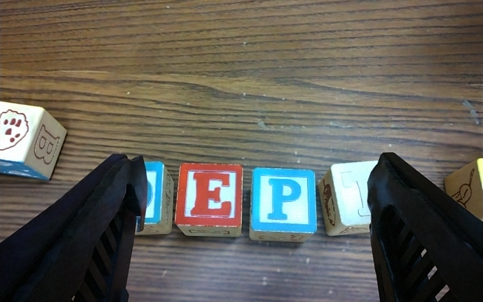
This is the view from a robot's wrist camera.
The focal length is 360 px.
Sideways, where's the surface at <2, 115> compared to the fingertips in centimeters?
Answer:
12.4 left
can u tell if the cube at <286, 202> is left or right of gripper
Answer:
right
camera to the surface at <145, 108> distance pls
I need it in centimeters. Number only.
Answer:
21.5
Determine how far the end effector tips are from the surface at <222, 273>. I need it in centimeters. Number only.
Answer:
10.3
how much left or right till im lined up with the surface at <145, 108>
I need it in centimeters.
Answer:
6.2 left
